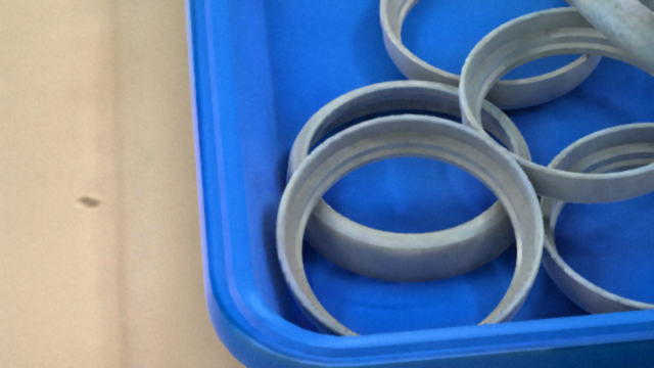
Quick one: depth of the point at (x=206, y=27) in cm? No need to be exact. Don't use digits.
forty-five centimetres
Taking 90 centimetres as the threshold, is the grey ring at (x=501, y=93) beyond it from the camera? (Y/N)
N
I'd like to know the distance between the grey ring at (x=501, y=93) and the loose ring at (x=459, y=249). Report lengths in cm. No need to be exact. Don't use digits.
five centimetres
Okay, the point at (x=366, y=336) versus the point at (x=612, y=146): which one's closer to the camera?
the point at (x=366, y=336)
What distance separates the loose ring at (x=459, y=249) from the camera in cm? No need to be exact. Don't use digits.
forty-two centimetres
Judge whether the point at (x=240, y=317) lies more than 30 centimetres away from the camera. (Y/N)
Y
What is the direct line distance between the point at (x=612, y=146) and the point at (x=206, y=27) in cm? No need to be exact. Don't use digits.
ten centimetres
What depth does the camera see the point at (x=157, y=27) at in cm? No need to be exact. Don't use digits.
fifty centimetres
